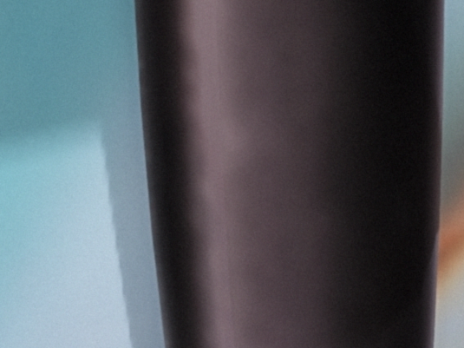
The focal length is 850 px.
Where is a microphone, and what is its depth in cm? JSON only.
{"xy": [332, 7], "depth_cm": 9.7}
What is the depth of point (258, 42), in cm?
9.8
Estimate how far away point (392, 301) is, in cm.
11.4
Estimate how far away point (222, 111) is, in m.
0.101
